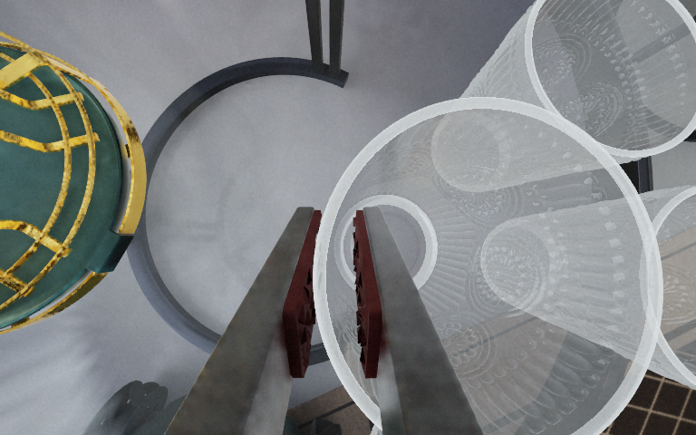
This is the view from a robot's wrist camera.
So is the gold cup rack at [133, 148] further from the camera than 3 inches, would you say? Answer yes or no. yes
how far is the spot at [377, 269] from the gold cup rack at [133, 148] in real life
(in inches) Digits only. 7.8
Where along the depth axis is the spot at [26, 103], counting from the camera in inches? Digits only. 5.0
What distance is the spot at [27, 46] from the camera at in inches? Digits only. 5.2
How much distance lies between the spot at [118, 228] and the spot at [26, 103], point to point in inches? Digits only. 3.2
